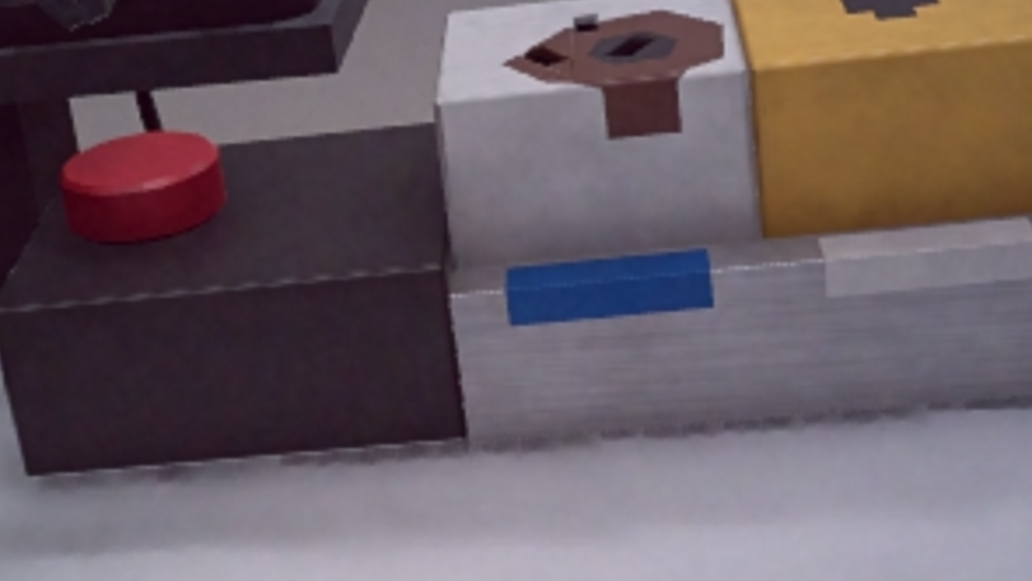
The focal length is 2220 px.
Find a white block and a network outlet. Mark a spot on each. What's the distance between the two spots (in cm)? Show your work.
White block: pixel (561, 92), depth ≈ 32.5 cm
Network outlet: pixel (855, 131), depth ≈ 32.3 cm
Offset in the image plane ≈ 4.3 cm
Depth offset = 32.5 - 32.3 = 0.2 cm
Total distance = sqrt(offset in the image plane^2 + depth offset^2) = sqrt(4.3^2 + 0.2^2) = 4.3 cm
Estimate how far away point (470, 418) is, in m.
0.336
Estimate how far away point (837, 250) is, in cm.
32.3
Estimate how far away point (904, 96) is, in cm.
32.0
